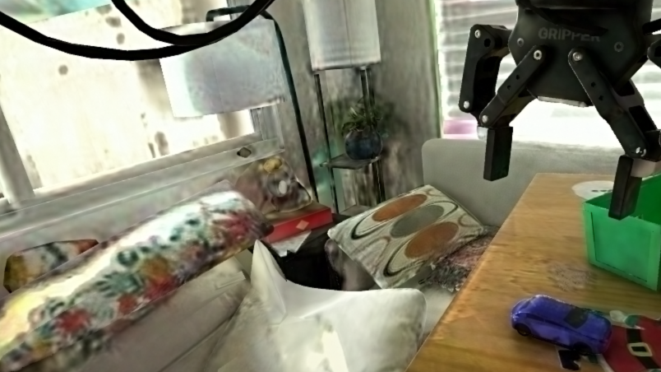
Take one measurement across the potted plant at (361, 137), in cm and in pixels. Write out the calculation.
Physical size: about 20.7 cm
Edges: (342, 127), (382, 148)
Apparent size = sqrt((382 - 342)^2 + (148 - 127)^2) = 45 px
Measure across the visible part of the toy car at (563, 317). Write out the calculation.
Physical size: about 3.2 cm
Edges: (555, 344), (568, 303)
Apparent size = sqrt((568 - 555)^2 + (344 - 303)^2) = 43 px
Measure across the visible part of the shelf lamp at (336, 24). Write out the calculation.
Physical size: about 29.5 cm
Edges: (305, 29), (376, 20)
Apparent size = sqrt((376 - 305)^2 + (29 - 20)^2) = 72 px
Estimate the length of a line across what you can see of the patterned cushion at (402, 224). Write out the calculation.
Physical size: about 26.6 cm
Edges: (387, 200), (428, 266)
Apparent size = sqrt((428 - 387)^2 + (266 - 200)^2) = 78 px
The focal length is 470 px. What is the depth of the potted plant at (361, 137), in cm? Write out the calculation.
Depth = focal length * physical size / apparent size = 470 * 20.7 / 45 = 216.2 cm
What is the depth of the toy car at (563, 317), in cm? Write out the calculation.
Depth = focal length * physical size / apparent size = 470 * 3.2 / 43 = 35.0 cm
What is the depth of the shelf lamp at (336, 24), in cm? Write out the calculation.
Depth = focal length * physical size / apparent size = 470 * 29.5 / 72 = 192.6 cm
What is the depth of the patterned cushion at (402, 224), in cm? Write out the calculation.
Depth = focal length * physical size / apparent size = 470 * 26.6 / 78 = 160.3 cm
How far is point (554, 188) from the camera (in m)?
0.645
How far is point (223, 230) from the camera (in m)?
1.278
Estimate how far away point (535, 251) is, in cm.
47.4
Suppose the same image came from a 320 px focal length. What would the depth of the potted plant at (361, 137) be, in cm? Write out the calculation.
Depth = focal length * physical size / apparent size = 320 * 20.7 / 45 = 147.2 cm
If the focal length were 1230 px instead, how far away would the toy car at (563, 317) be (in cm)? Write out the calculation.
Depth = focal length * physical size / apparent size = 1230 * 3.2 / 43 = 91.5 cm
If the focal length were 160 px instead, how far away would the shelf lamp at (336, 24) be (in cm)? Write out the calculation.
Depth = focal length * physical size / apparent size = 160 * 29.5 / 72 = 65.6 cm
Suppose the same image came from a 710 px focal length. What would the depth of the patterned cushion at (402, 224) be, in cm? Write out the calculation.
Depth = focal length * physical size / apparent size = 710 * 26.6 / 78 = 242.1 cm
